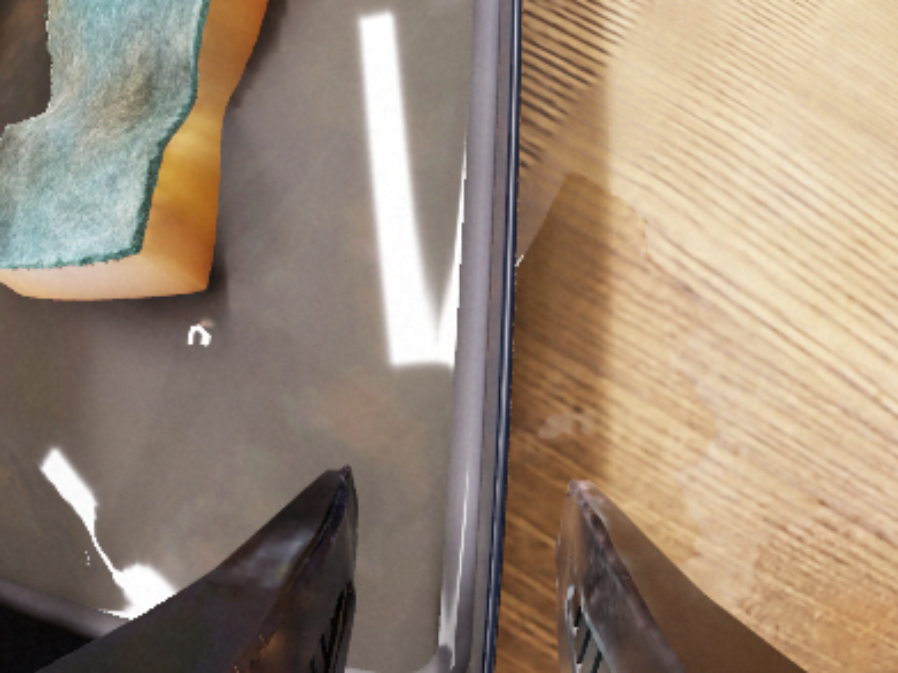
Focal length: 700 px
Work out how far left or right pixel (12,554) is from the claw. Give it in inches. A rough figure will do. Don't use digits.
four inches to the left
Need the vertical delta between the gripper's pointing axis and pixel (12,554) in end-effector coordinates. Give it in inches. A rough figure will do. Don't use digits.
two inches down
